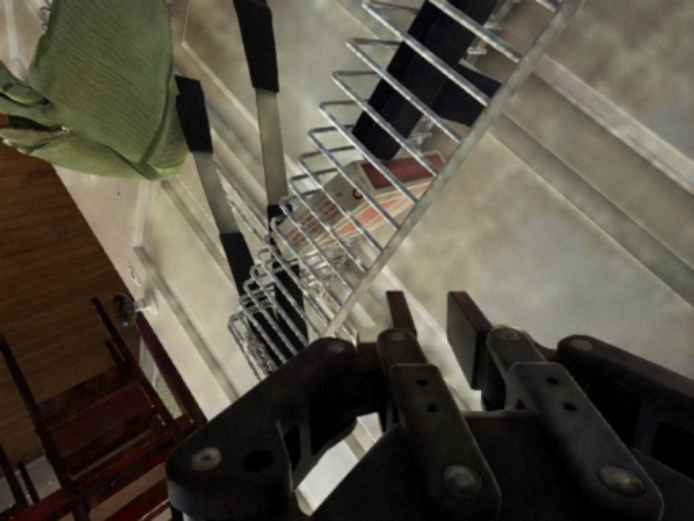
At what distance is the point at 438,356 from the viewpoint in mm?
322

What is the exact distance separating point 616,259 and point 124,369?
76.92 inches

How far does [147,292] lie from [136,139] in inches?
16.18

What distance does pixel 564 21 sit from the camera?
0.330 ft

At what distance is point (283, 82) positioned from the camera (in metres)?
0.346

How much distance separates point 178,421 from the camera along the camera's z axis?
71.13 inches

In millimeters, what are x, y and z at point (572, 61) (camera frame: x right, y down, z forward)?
(111, -98, 204)

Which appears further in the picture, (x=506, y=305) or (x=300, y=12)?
(x=300, y=12)

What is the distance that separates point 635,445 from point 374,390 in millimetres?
68

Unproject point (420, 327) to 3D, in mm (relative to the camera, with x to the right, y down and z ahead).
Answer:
(58, 53, 326)

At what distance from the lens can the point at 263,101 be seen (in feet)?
0.876

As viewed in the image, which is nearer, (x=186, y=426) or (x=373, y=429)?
(x=373, y=429)

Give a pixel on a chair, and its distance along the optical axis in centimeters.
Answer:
(57,423), 160.2 centimeters

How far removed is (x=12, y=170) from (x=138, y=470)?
1.110 metres

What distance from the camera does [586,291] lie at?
23.2 centimetres

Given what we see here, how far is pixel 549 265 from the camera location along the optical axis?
0.241 metres

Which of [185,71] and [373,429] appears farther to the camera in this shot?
[185,71]

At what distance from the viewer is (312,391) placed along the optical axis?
10.3cm
